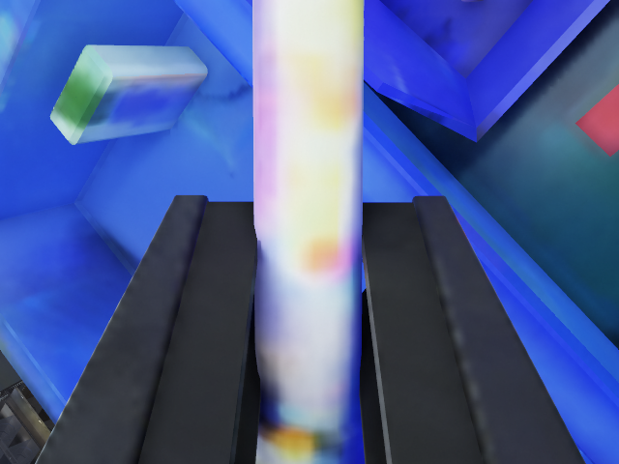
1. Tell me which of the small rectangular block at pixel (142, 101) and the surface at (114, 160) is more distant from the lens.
The more distant is the surface at (114, 160).
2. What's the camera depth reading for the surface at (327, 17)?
I'd say 6.6 cm.
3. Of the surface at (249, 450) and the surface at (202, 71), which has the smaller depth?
The surface at (249, 450) is closest.
